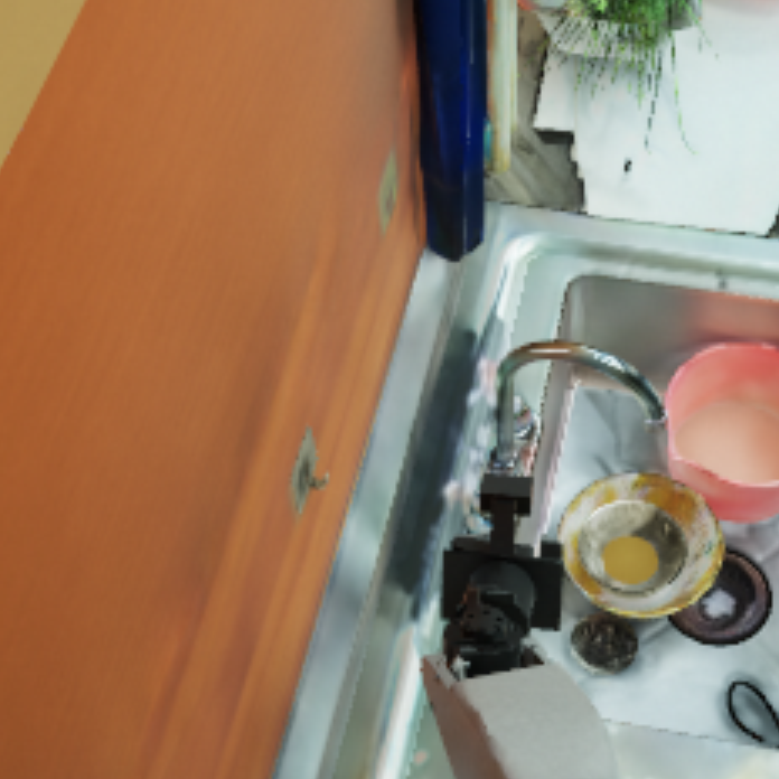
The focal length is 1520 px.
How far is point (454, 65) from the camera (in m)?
1.274
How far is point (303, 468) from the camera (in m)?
1.146
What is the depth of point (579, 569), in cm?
161.8
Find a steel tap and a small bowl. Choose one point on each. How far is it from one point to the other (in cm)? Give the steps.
Steel tap: pixel (522, 454), depth ≈ 148.1 cm
Small bowl: pixel (632, 552), depth ≈ 162.4 cm
Difference across the image ≈ 16.2 cm
Depth difference = 162.4 - 148.1 = 14.3 cm
Distance = √(difference across the image² + depth difference²) = √(16.2² + 14.3²) = 21.6 cm
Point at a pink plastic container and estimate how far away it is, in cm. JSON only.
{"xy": [733, 411], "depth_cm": 172.3}
